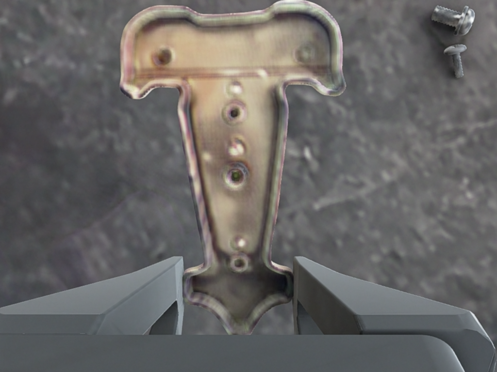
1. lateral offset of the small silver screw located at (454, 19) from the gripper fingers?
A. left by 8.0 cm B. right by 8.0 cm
B
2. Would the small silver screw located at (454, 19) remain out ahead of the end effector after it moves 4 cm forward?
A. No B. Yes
B
